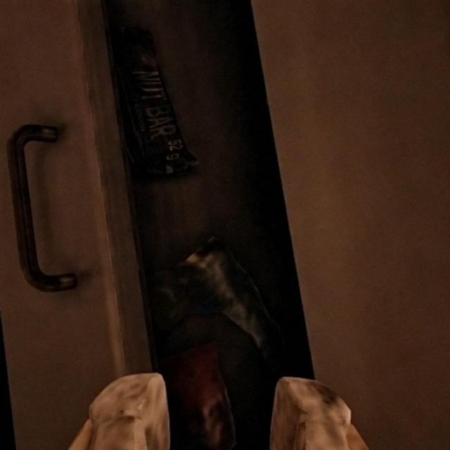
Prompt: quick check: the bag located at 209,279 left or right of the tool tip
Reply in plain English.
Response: Hmm, left.

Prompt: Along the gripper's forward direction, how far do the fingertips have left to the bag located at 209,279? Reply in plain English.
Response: Something like 245 millimetres.

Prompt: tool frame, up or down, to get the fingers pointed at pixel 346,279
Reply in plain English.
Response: For pointing at pixel 346,279, the required vertical shift in the gripper's own frame is down.

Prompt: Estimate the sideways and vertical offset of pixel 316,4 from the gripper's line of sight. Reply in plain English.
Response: Move 36 millimetres to the right and 73 millimetres up to align with pixel 316,4.

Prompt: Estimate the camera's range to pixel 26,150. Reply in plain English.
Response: 323 millimetres or so.

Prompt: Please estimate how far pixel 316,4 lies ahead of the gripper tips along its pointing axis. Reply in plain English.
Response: It's 116 millimetres.

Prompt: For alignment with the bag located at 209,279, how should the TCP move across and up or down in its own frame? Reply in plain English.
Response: The in-plane displacement from the gripper axis to the bag located at 209,279 amounts to 12 millimetres to the left and 159 millimetres down.

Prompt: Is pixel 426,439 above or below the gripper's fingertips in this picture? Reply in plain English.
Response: Pixel 426,439 appears below the gripper's fingertips in the picture.

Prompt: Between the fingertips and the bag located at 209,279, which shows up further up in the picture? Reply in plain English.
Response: In the picture, the bag located at 209,279 appears further up.

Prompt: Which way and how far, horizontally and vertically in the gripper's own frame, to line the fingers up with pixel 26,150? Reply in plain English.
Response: Aligning the claw with pixel 26,150 in the gripper's own frame takes 133 millimetres to the left and 30 millimetres down.

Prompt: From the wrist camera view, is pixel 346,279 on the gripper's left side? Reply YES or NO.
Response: NO

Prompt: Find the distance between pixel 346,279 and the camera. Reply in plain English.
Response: It's roughly 177 millimetres from the lens.

